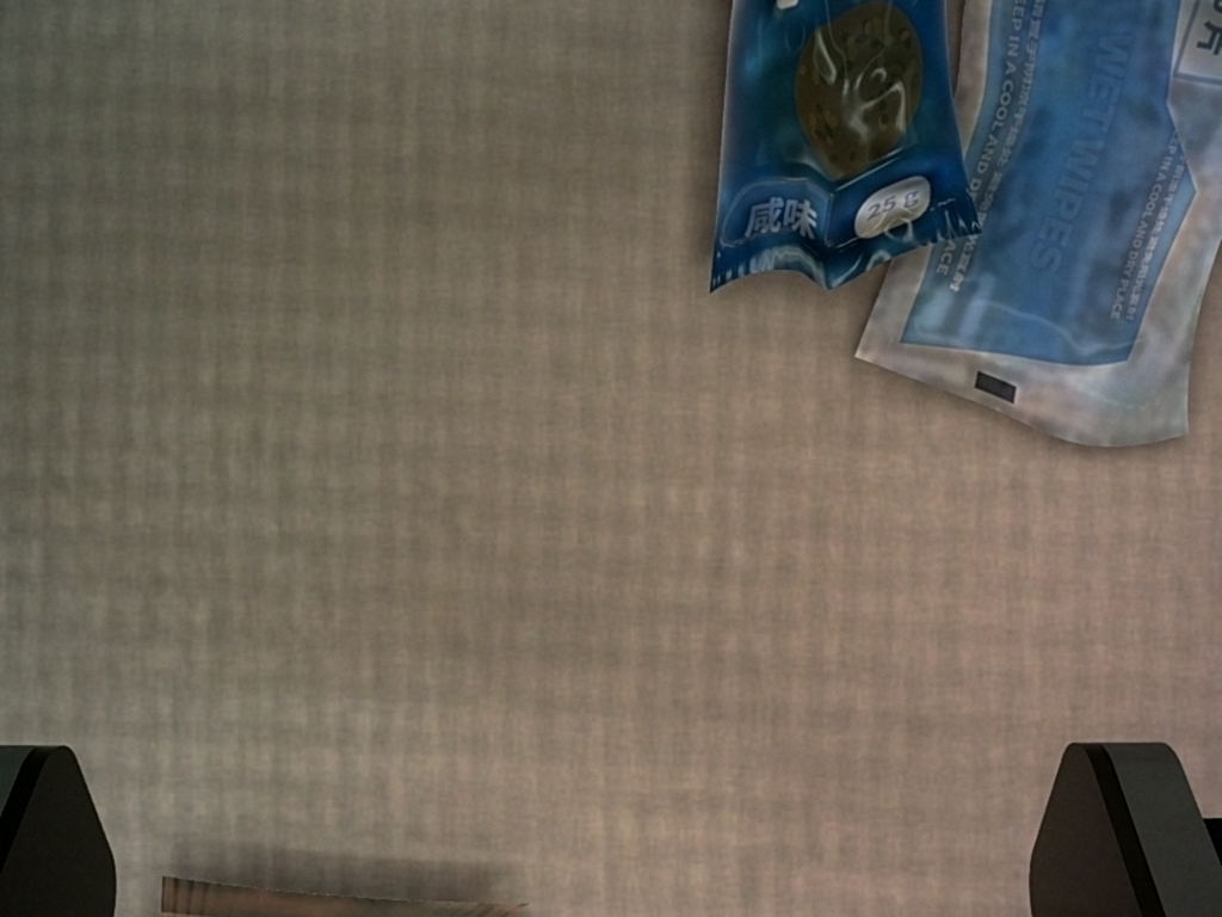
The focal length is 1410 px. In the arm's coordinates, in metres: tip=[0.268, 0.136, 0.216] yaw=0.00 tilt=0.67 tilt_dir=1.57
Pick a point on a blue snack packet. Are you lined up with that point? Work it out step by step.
Blue snack packet: at (812, 102)
Where the gripper would land if lowered vertically: (600, 554)
Error right in the image ≈ 0.046 m
Error up in the image ≈ 0.101 m
Image right, in the arm's axes = (cos(yaw), sin(yaw)) = (cos(0.00), sin(0.00)) = (1.000, 0.000)
Image up, in the arm's axes = (-sin(yaw), cos(yaw)) = (0.000, 1.000)
Move = error right × image right + error up × image up = 0.046 × (1.000, 0.000) + 0.101 × (0.000, 1.000) = (0.046, 0.101) m
New position = tip + move = (0.268, 0.136) + (0.046, 0.101) = (0.314, 0.237) m
Distance to move = √(0.046² + 0.101²) = 0.111 m
Lined up (within 0.02 m)? 0.111 ≥ 0.02, so no
